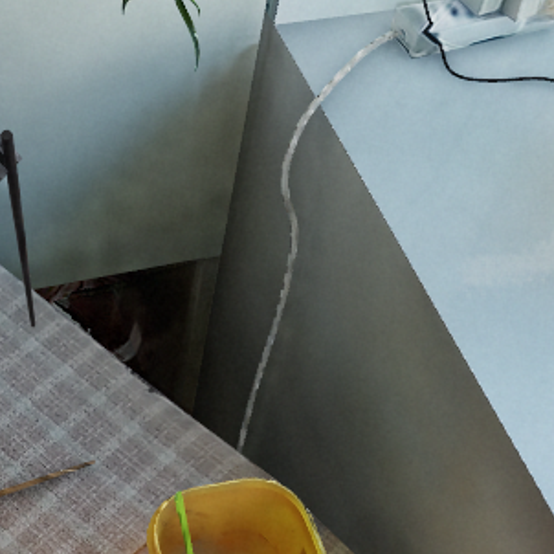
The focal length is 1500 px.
What's the camera's distance to the black chopstick located at (13, 171), in centimeters?
89.0 cm.
Does the camera see the surface at (266, 520) at a greater distance than the surface at (10, 177)? Write 1 for yes and 0 for no.
1
Depth of the surface at (272, 488) from the viewer, in centimeters?
108.7 cm.
